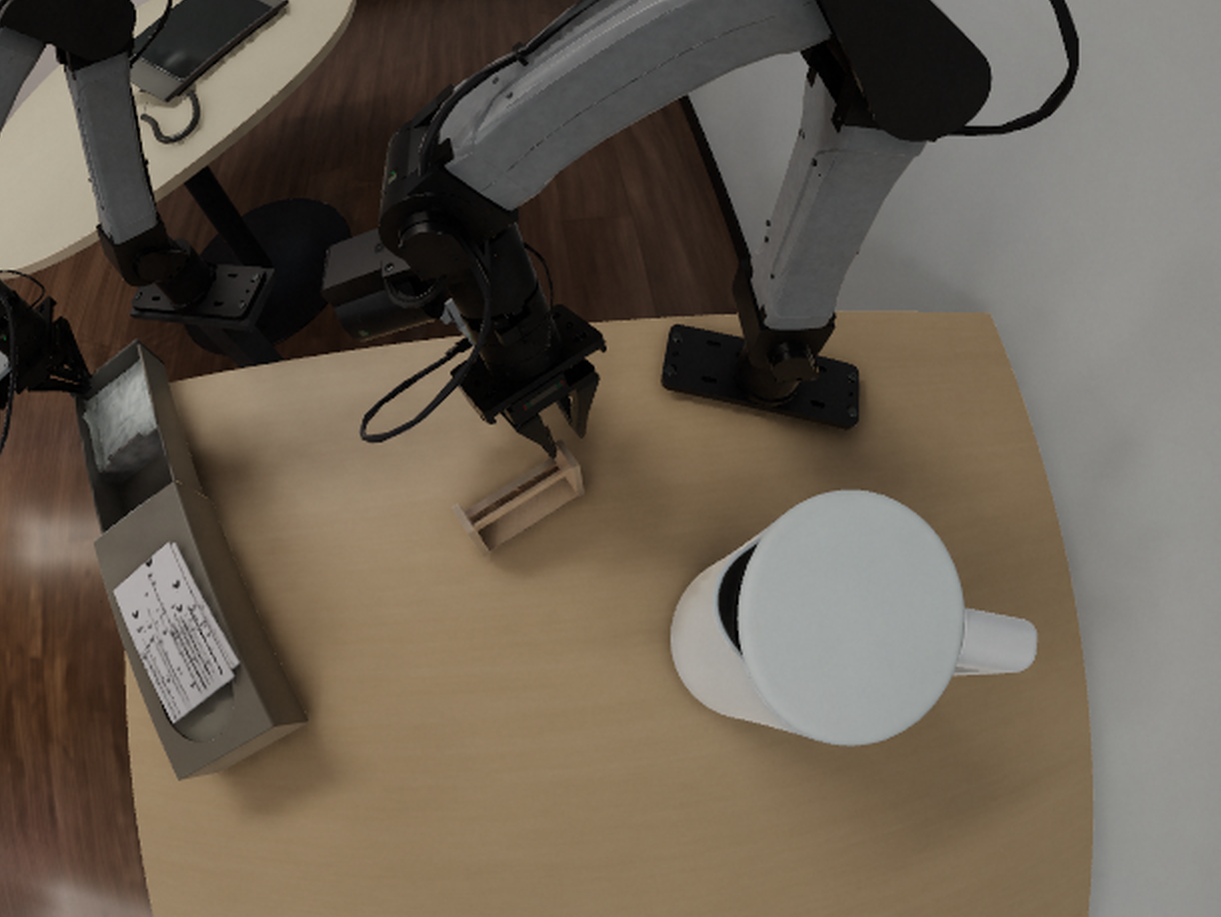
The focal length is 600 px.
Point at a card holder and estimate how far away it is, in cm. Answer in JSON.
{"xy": [565, 481], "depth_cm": 53.8}
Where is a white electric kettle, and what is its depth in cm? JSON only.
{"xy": [789, 641], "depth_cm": 27.4}
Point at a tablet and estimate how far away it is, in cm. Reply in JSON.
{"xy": [187, 25], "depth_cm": 76.5}
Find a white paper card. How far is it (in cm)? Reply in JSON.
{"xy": [183, 659], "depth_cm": 42.0}
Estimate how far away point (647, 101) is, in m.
0.231
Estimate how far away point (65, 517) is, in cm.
133.0
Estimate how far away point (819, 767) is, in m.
0.455
